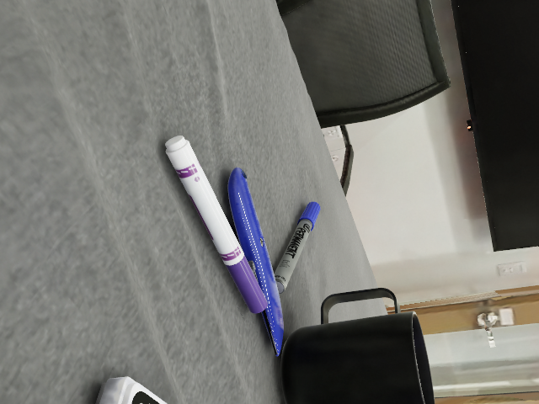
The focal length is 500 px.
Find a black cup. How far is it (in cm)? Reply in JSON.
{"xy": [308, 360], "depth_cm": 36.9}
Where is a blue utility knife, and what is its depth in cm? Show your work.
Position in the image: (273, 314)
Opposite edges: (231, 170), (281, 345)
Apparent size = √((281 − 231)² + (345 − 170)²) = 182 px
Real size ≈ 13.6 cm
Distance from the camera = focal length × real size ÷ apparent size = 500 × 13.6 ÷ 182 = 37.4 cm
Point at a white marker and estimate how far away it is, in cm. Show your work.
Position in the image: (213, 220)
Opposite edges: (193, 206), (215, 195)
Apparent size = √((215 − 193)² + (206 − 195)²) = 25 px
Real size ≈ 1.5 cm
Distance from the camera = focal length × real size ÷ apparent size = 500 × 1.5 ÷ 25 = 30.0 cm
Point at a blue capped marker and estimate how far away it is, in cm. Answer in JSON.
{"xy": [289, 256], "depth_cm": 42.9}
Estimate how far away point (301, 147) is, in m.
0.580
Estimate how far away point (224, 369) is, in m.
0.301
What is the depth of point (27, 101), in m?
0.200
